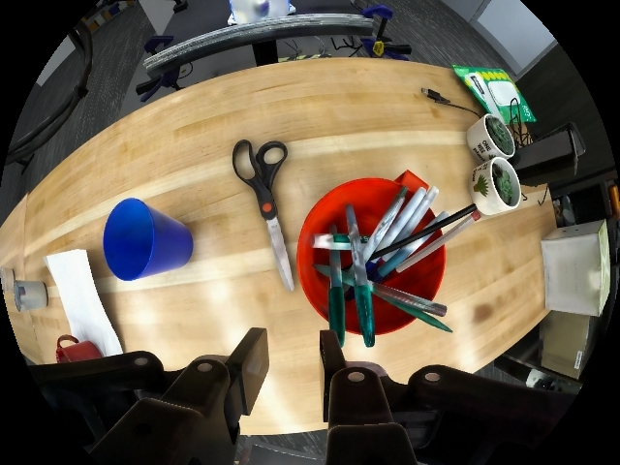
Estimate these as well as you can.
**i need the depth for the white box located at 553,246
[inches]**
I'd estimate 9.1 in.

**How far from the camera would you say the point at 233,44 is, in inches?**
14.5 in or so.

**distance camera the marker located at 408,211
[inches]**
I'd estimate 7.1 in.

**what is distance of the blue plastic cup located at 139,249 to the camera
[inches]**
I'd estimate 8.2 in.

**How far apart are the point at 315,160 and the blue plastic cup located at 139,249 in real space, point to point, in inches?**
Around 10.0 in, point to point.

